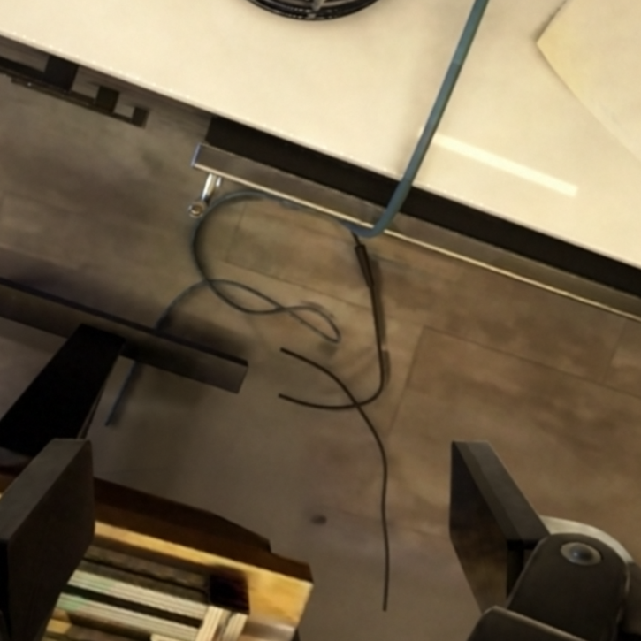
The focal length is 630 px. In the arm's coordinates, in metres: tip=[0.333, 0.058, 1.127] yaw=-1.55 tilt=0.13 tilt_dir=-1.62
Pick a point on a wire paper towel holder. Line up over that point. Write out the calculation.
Wire paper towel holder: at (289, 11)
Where the gripper would land: (227, 193)
Gap right in the image ≈ 0.035 m
Gap up in the image ≈ 0.167 m
Image right, in the arm's axes = (cos(yaw), sin(yaw)) = (cos(-1.55), sin(-1.55)) = (0.021, -1.000)
Image up, in the arm's axes = (-sin(yaw), cos(yaw)) = (1.000, 0.021)
Move = gap right × image right + gap up × image up = 0.035 × (0.021, -1.000) + 0.167 × (1.000, 0.021) = (0.168, -0.031) m
Goal = tip + move = (0.333, 0.058) + (0.168, -0.031) = (0.501, 0.027) m
Distance to move = √(0.168² + (-0.031)²) = 0.171 m
Already lined up (within 0.02 m)? 0.171 ≥ 0.02, so no
